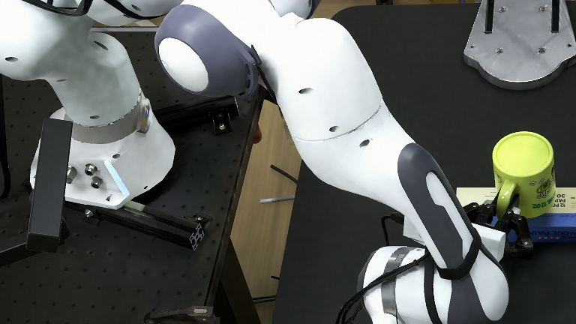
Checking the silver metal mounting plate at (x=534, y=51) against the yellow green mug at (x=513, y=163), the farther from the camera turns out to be the silver metal mounting plate.
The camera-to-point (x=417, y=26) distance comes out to 2.03 m.
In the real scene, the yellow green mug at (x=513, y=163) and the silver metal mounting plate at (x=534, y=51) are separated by 0.39 m, point to point.
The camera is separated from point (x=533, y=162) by 1.59 m.
